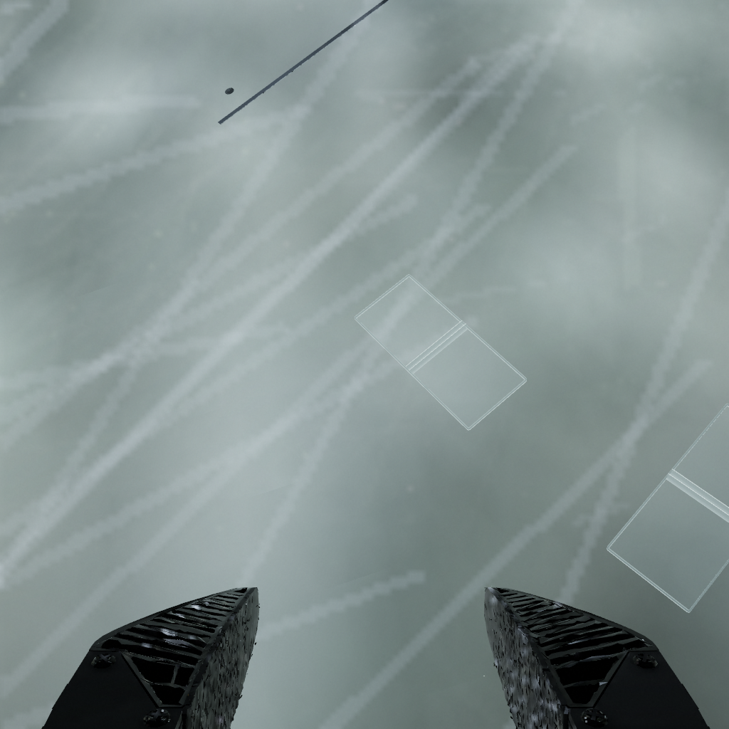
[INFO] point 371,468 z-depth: 43.3 cm.
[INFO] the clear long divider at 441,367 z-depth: 45.4 cm.
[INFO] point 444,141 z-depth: 55.4 cm.
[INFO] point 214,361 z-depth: 49.3 cm.
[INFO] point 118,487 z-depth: 45.9 cm.
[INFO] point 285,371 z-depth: 47.9 cm.
